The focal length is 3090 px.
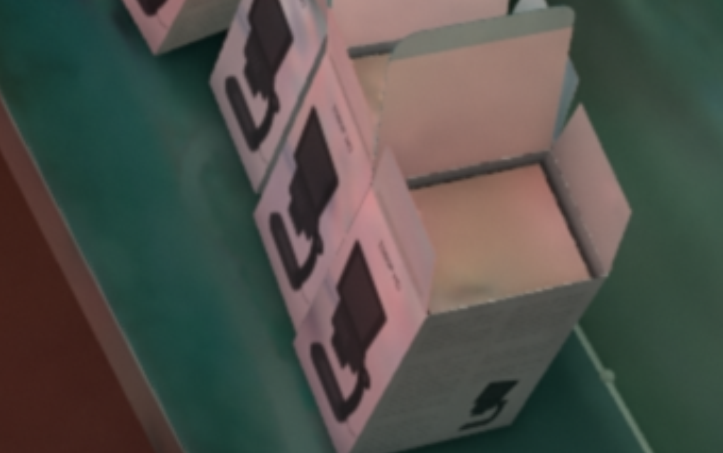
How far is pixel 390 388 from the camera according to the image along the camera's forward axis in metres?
2.248

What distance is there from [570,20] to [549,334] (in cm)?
24.2

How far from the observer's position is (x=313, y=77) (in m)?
2.320

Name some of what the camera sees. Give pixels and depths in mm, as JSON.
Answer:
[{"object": "open box", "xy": [445, 258], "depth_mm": 2196}]

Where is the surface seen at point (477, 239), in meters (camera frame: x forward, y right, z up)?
(2.211, 0.083, -0.009)

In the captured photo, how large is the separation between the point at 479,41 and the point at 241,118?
1.132 ft

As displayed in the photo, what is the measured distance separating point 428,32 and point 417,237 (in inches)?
5.52

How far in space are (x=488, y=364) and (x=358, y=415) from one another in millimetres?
106

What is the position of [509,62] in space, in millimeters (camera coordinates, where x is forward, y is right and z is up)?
(2184, 104, 115)

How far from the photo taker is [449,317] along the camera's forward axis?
2174 millimetres

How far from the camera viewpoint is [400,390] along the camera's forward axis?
2259 millimetres

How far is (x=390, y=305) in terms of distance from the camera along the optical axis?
86.96 inches

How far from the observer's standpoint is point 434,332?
2.187 meters

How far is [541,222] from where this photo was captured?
2233mm

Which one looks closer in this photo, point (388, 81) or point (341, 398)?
point (388, 81)

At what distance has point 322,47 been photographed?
228.4 centimetres

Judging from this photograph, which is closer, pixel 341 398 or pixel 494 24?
pixel 494 24
